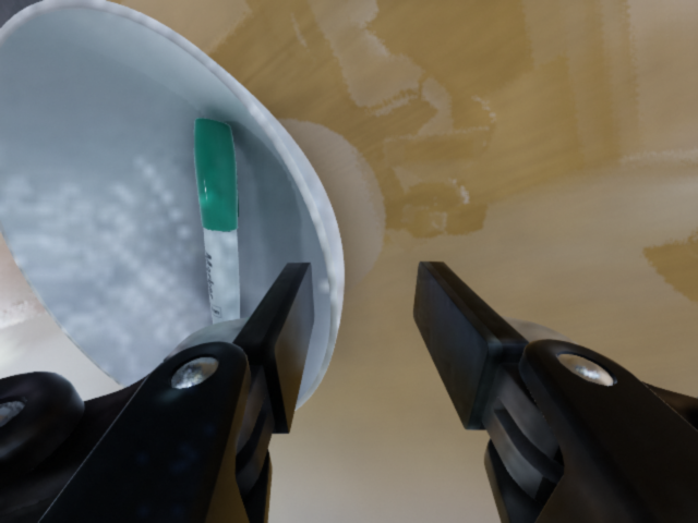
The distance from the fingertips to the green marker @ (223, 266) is 9.2cm.
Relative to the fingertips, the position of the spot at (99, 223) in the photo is higher.
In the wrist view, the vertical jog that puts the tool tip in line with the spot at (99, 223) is 0.9cm up.
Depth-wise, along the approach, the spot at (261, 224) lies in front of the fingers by 8.0cm.
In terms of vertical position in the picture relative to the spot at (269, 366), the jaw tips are further up.
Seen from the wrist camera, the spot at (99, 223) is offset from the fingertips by 16.0cm to the left.
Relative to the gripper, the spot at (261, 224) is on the left.
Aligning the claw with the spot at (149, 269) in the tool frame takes 14.8cm to the left and 2.6cm down.
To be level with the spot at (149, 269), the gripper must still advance 8.0cm.
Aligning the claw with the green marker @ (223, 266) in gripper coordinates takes 7.7cm to the left and 1.1cm down.
